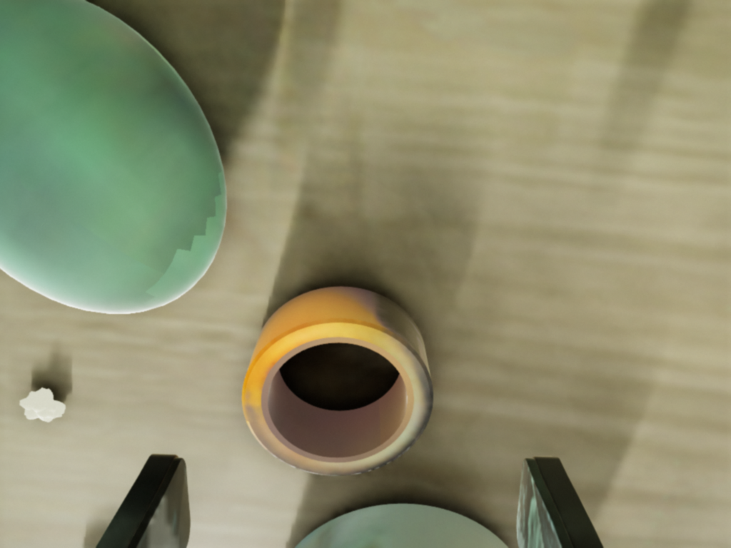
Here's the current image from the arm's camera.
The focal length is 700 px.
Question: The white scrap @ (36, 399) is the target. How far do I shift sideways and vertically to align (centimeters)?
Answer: The move is 8.9 centimetres left and 0.0 centimetres up.

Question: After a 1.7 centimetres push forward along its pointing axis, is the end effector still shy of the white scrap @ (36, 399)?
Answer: Yes

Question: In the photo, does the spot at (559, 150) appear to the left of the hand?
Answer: No

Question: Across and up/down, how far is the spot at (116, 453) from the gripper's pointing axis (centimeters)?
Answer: In the gripper's frame, pointing the fingers straight at the spot at (116, 453) calls for a shift of 7.0 centimetres left and 2.0 centimetres down.

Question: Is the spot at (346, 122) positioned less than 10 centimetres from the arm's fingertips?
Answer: Yes

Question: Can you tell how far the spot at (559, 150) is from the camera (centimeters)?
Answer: 17.7 centimetres from the camera.

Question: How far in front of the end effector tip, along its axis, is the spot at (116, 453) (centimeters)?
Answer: Roughly 3.6 centimetres.

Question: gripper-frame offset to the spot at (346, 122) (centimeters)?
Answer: In the end effector's frame, the offset from the fingertips to the spot at (346, 122) is 0.2 centimetres left, 7.6 centimetres up and 3.4 centimetres forward.

